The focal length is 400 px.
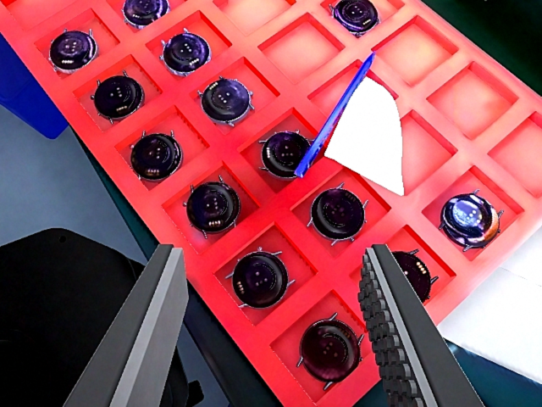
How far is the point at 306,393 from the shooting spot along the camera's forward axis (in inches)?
11.31

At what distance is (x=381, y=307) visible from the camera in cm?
10.1

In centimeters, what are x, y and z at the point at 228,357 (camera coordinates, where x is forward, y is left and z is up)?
(30.4, 3.3, -11.7)

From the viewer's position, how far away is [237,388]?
29.7cm

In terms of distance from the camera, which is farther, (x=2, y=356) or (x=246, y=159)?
(x=2, y=356)

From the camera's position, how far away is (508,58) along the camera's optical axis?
39.3 centimetres

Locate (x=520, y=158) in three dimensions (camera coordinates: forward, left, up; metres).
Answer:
(0.337, -0.211, 0.038)

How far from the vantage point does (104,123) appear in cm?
35.3

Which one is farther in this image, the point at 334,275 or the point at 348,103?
the point at 348,103

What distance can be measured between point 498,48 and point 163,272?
42.1 cm

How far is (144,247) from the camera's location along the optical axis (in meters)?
0.33

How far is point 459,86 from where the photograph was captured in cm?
36.1

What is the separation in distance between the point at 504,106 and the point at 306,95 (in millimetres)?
177

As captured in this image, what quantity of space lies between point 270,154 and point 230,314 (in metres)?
0.13

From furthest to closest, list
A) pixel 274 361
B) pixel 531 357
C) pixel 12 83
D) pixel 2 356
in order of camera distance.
1. pixel 12 83
2. pixel 2 356
3. pixel 531 357
4. pixel 274 361

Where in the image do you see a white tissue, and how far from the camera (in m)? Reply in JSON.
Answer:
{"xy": [373, 134], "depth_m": 0.328}

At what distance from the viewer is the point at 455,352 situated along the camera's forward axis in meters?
0.31

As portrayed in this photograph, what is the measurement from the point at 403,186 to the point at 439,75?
0.11 m
